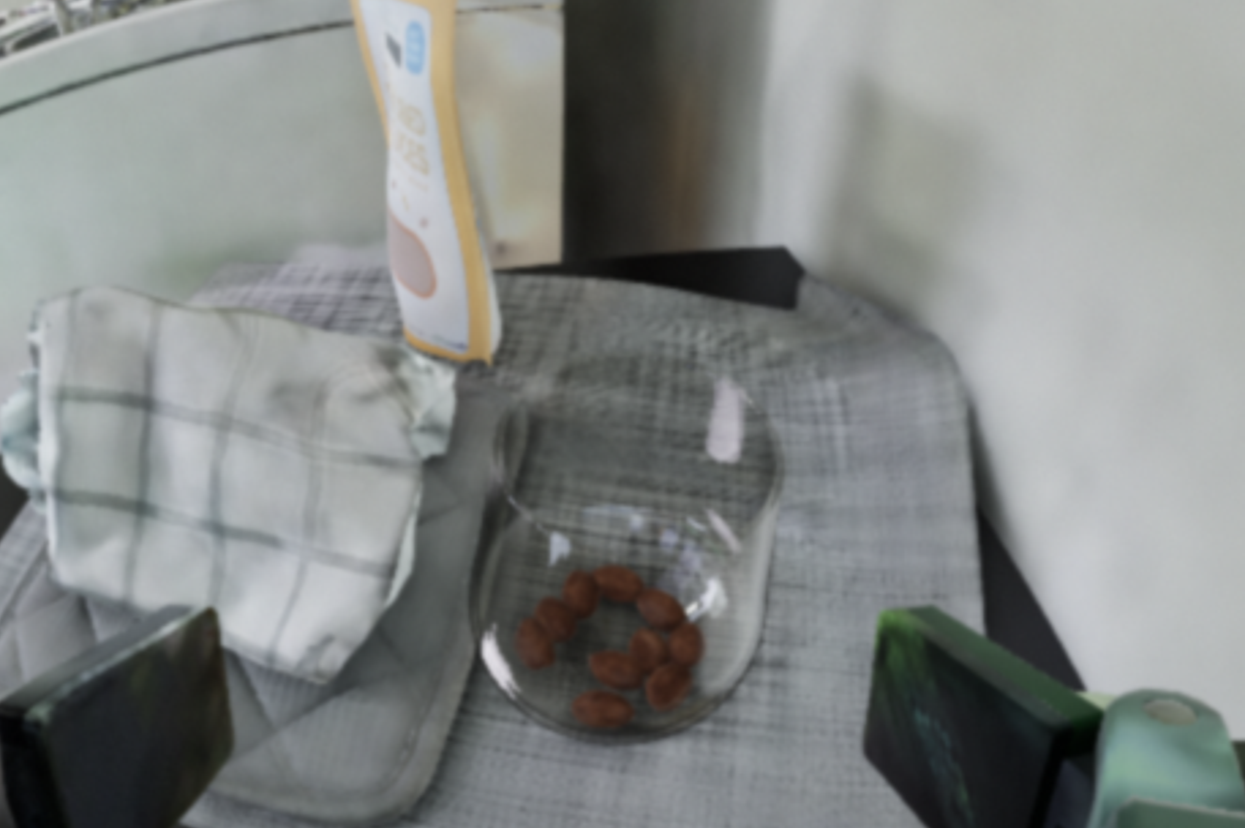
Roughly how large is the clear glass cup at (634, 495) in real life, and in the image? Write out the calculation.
Physical size ≈ 10.9 cm
Endpoints: (594, 743), (658, 354)
Size in pixels = √((658 - 594)² + (743 - 354)²) = 394 px
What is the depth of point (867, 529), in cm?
28.3
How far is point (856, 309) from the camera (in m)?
0.353
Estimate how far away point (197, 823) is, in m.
0.201
